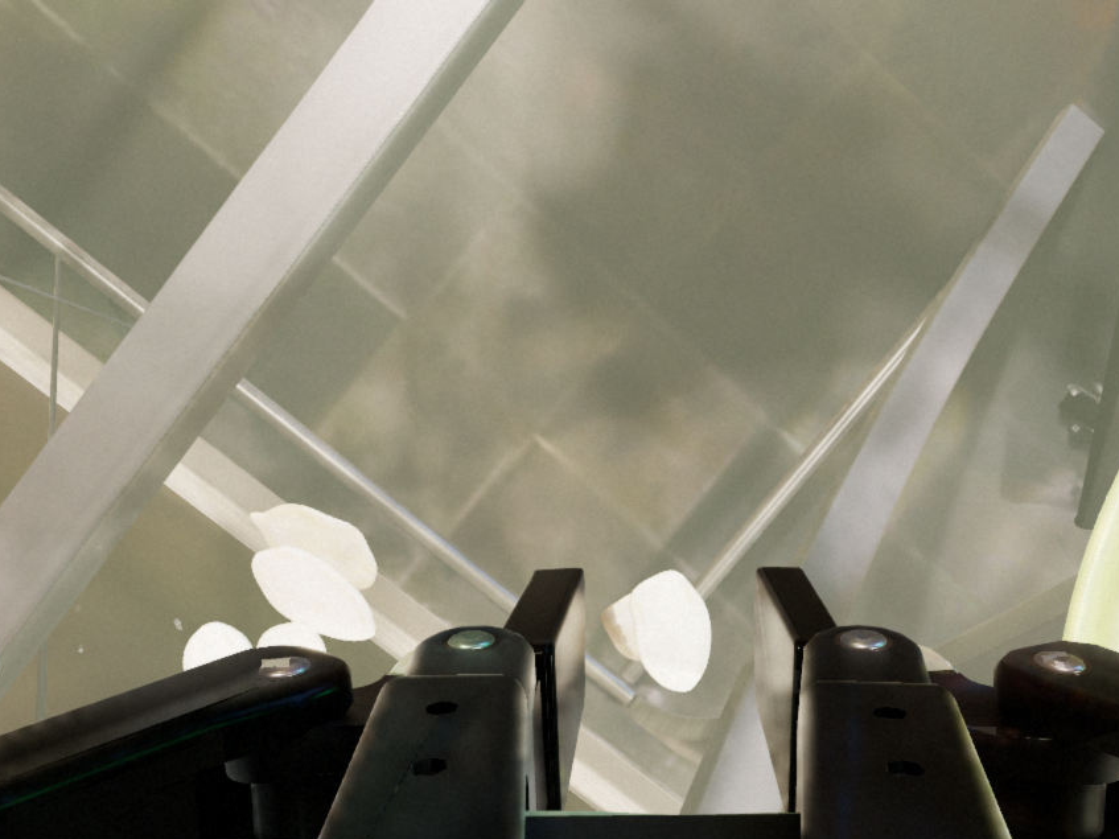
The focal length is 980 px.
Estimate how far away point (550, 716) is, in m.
0.111
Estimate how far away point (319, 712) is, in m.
0.093
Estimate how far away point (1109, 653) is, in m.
0.098
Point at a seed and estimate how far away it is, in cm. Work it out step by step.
Position in the image: (671, 605)
Opposite edges: (662, 572), (683, 692)
Apparent span = √((683 − 662)² + (692 − 572)²) = 122 px
Actual span ≈ 1.9 cm
Distance from the camera = focal length × actual span / apparent span = 980 × 1.9 / 122 = 15.3 cm
